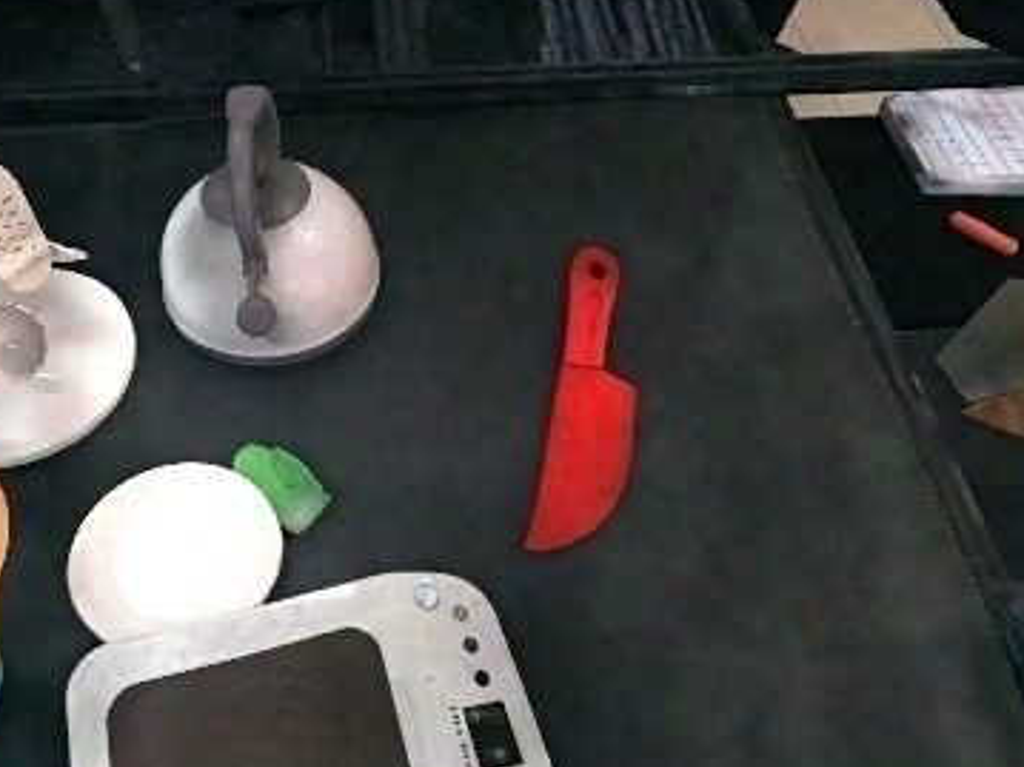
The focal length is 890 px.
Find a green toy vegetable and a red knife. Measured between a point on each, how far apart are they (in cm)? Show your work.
Green toy vegetable: pixel (306, 500), depth ≈ 43.8 cm
Red knife: pixel (574, 494), depth ≈ 44.1 cm
Difference in the image plane ≈ 13.3 cm
Depth difference = 44.1 − 43.8 = 0.3 cm
Straight-line distance = √(difference in the image plane² + depth difference²) = √(13.3² + 0.3²) = 13.3 cm
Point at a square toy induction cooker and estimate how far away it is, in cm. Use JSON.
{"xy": [278, 765], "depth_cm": 34.2}
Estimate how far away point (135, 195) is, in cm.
56.9
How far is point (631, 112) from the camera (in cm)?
61.1
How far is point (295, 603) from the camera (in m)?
0.379
